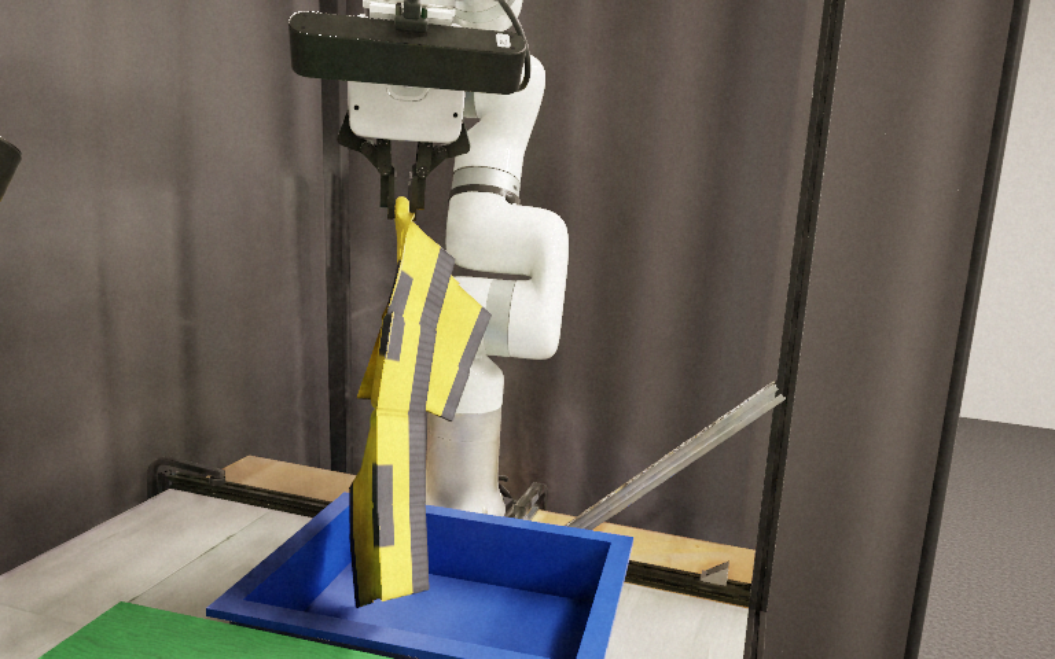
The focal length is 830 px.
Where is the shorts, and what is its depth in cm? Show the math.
Location: (430, 339)
Opposite edges: (376, 599), (445, 251)
Span in pixels = sqrt((445 - 376)**2 + (599 - 251)**2) = 355 px
True span ~ 30.9 cm
Distance = focal length * true span / span in pixels = 830 * 30.9 / 355 = 72.2 cm
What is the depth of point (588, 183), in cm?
142.1
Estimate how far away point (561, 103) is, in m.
1.398
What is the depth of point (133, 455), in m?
1.153
